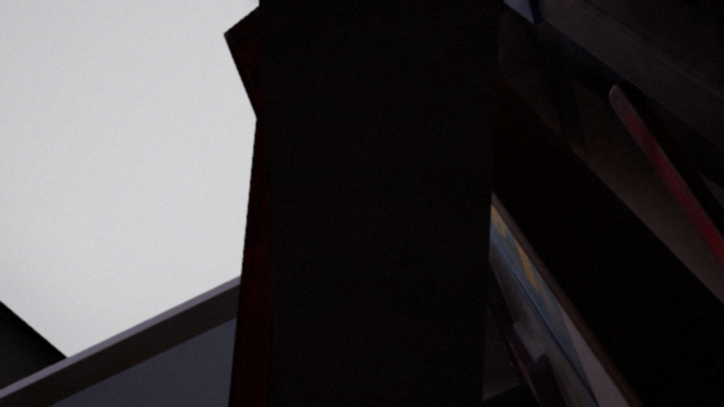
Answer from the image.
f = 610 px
Input: What is the Euclidean distance between the surface at (645, 147) and the surface at (603, 330)?
Output: My estimate is 0.215m.
Input: Are the camera and the surface at (645, 147) more than 0.3m apart? (Y/N)
Output: Y.
Input: Camera-to-surface at (522, 23) range?
Output: Estimated at 0.641m.
Input: The surface at (680, 284) is how far from the surface at (422, 219)?
Output: 0.213m or so.
Input: What's the depth of the surface at (422, 219) in this frame?
Output: 0.026m or so.
Input: Which of the two, the surface at (640, 358) or the surface at (525, 61), is further from the camera?
Output: That's the surface at (525, 61).
Input: What's the distance from my viewpoint to the surface at (680, 284)?
Output: The surface at (680, 284) sits about 0.209m away.
